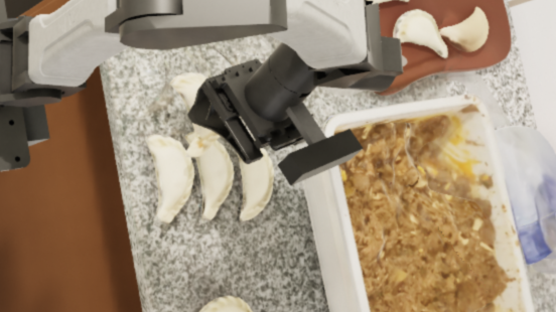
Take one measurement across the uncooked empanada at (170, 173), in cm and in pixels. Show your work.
Actual span ≈ 9.3 cm
Endpoints: (167, 136), (175, 215)
Span in the image = √((175 - 167)² + (215 - 136)²) = 79 px
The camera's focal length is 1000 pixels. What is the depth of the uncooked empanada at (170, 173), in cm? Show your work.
Distance from the camera = focal length × actual span / span in the image = 1000 × 9.3 / 79 = 117.7 cm
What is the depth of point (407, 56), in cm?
139.9
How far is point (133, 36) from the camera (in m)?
0.747
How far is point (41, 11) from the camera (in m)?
1.454
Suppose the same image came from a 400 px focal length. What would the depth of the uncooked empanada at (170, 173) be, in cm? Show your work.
Distance from the camera = focal length × actual span / span in the image = 400 × 9.3 / 79 = 47.1 cm
